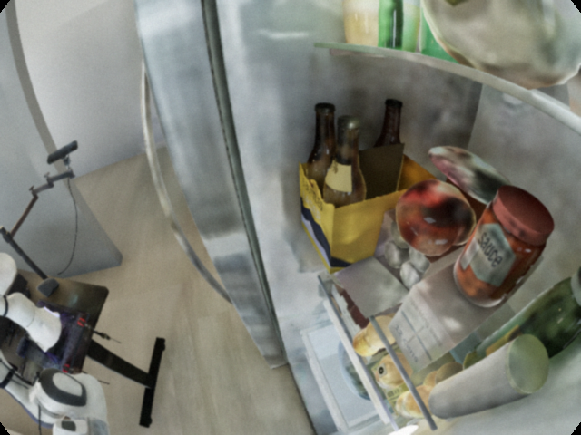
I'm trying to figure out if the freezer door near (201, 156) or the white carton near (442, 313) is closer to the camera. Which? the white carton
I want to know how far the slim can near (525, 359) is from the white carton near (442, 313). 104 millimeters
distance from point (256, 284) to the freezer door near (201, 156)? 373 millimeters
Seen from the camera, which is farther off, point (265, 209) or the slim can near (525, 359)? point (265, 209)
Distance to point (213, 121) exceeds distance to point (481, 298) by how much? 141 millimeters
